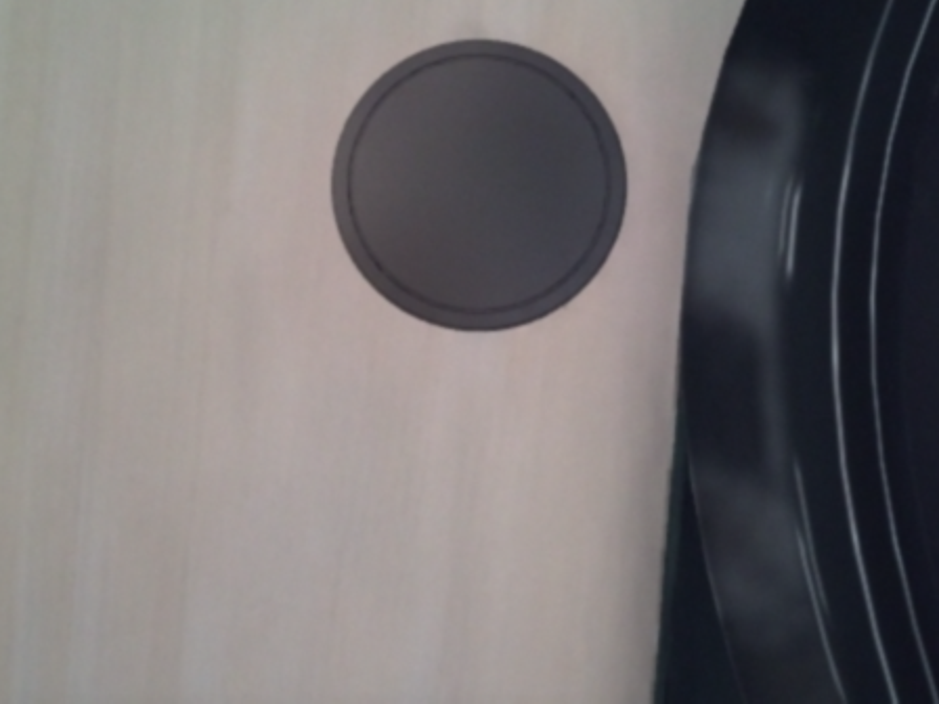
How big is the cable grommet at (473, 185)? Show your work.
True size ≈ 4.9 cm
Edge pixels: (331, 185), (626, 185)
Size in pixels = 626 - 331 = 295 px
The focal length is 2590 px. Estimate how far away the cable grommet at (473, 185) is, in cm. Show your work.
Depth = focal length * true size / size in pixels = 2590 * 4.9 / 295 = 43.0 cm
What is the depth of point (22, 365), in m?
0.434
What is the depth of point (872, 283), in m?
0.202
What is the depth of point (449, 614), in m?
0.428
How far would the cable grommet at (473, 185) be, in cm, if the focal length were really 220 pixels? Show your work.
Depth = focal length * true size / size in pixels = 220 * 4.9 / 295 = 3.7 cm
